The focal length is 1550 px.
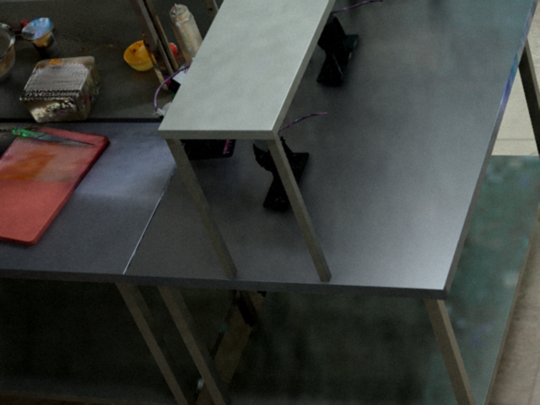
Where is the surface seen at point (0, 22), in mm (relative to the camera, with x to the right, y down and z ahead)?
(-930, -622, 5366)

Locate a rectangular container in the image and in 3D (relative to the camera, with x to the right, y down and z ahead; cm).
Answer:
(58, 79), at (-65.7, -38.2, 483.4)

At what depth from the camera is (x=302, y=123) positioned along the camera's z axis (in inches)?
178.58

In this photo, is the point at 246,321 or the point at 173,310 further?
the point at 246,321

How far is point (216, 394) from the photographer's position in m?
4.671

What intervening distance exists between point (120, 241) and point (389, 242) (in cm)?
79.8

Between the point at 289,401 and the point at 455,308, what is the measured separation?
1.903 ft

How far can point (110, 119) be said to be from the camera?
4798 mm

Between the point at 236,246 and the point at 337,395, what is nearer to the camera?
the point at 236,246

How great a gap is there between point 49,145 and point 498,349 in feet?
4.899

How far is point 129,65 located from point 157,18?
538mm

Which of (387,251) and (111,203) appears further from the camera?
(111,203)

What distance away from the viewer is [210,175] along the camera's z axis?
4489mm

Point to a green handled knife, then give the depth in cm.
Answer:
(51, 138), 478.1 cm

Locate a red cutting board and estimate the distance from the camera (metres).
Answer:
(52,169), 4.685 metres

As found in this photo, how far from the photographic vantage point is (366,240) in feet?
13.502

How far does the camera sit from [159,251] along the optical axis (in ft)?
14.162

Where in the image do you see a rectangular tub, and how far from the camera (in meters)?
[51,109], 4.815 meters

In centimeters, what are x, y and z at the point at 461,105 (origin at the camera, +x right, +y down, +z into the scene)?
(54.0, -27.5, 439.4)

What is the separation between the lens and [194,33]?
473.4 centimetres

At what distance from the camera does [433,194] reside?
4.167m
